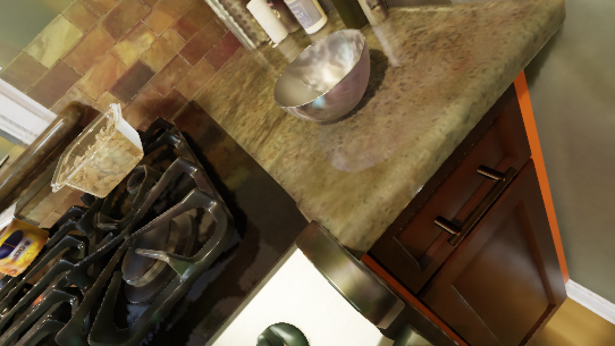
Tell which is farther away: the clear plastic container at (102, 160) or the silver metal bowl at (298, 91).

The clear plastic container.

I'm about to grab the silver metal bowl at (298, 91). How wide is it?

11.7 cm.

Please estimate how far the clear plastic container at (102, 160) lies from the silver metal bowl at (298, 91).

32.4 cm.

